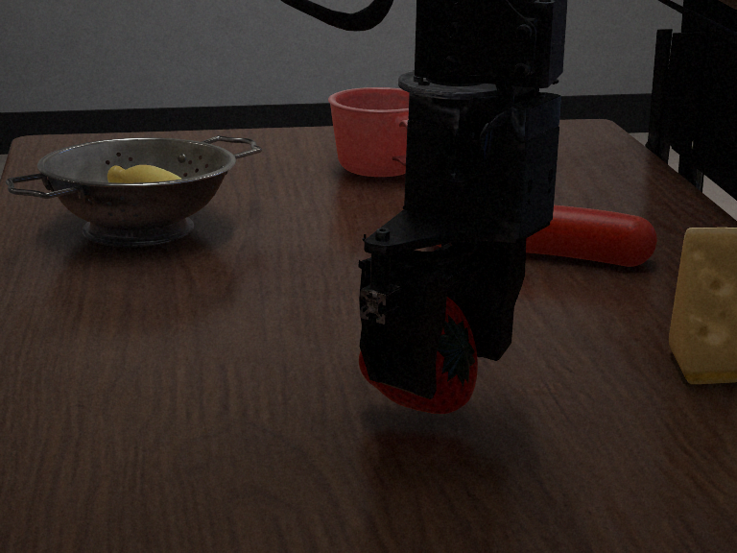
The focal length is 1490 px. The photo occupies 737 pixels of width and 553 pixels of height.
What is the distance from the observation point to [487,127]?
48.3 cm

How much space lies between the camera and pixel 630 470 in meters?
0.53

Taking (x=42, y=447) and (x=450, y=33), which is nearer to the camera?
(x=450, y=33)

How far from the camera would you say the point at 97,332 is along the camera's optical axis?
2.108 feet

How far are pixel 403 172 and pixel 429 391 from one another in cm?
35.7

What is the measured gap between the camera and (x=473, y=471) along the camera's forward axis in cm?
52.5

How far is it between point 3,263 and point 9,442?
19.8 cm

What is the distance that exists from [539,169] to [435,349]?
0.07m

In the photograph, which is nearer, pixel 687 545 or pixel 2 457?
pixel 687 545

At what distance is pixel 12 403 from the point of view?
1.884 feet

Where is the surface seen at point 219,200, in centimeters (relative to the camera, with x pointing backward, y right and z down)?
(-82.4, -8.3, -4.2)

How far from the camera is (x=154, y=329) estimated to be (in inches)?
25.43

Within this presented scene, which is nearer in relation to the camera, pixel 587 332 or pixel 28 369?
pixel 28 369

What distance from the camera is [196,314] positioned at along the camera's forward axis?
2.176 ft

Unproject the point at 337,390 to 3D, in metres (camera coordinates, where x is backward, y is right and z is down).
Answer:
(-0.588, -0.012, 0.045)

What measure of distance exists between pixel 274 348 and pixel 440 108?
0.542ft

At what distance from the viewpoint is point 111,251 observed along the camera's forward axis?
742 mm
